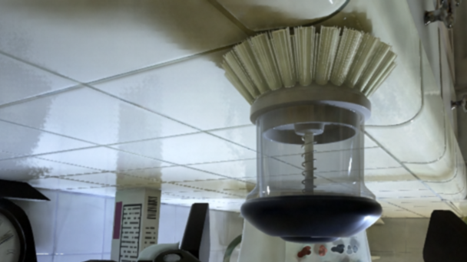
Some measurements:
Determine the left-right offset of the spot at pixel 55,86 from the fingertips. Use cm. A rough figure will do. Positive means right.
-13

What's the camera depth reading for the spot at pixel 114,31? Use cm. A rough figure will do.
17

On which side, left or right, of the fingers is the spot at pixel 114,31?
left

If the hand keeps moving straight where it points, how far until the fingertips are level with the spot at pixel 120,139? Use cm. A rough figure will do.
19

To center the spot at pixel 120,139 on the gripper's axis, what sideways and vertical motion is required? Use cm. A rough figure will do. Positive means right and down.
(-13, 2)

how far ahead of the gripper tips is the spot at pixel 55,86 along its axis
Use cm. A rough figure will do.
8

